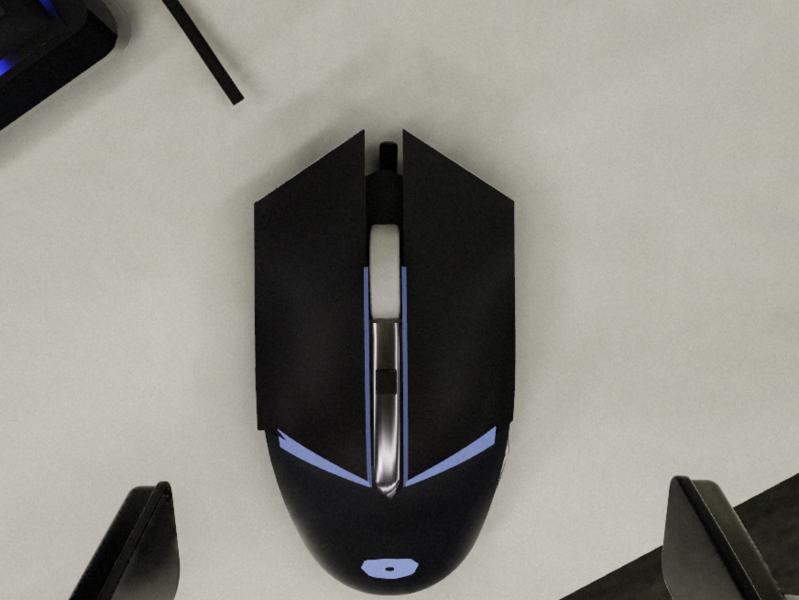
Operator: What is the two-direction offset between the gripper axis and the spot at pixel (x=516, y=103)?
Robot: Right: 0.9 inches, up: 2.5 inches
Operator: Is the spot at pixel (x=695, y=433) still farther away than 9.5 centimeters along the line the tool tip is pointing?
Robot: No
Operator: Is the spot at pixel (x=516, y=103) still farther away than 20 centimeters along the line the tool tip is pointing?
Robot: No
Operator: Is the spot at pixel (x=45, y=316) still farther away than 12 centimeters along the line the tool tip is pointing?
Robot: No
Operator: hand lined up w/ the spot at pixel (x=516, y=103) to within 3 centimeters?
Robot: No
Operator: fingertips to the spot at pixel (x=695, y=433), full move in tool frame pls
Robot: Right: 3.0 inches, down: 1.1 inches, forward: 2.6 inches
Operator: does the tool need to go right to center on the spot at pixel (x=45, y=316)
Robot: No
